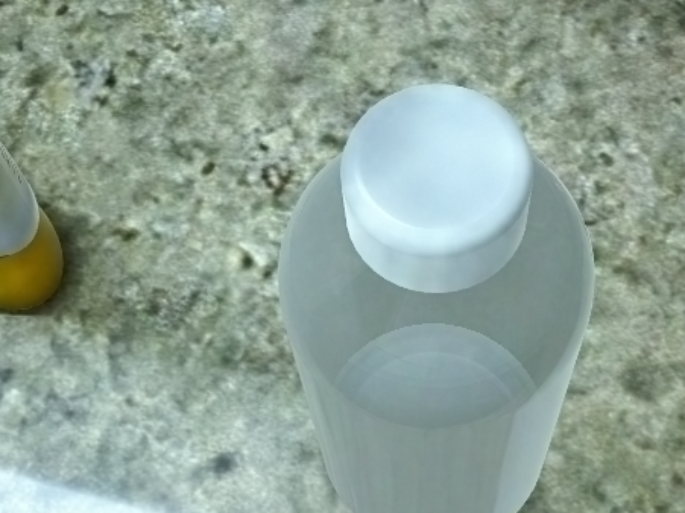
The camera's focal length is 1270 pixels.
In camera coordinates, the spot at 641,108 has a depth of 37.7 centimeters.
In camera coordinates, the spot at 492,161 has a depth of 19.5 centimeters.
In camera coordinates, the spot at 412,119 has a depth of 19.9 centimeters.
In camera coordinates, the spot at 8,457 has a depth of 34.1 centimeters.
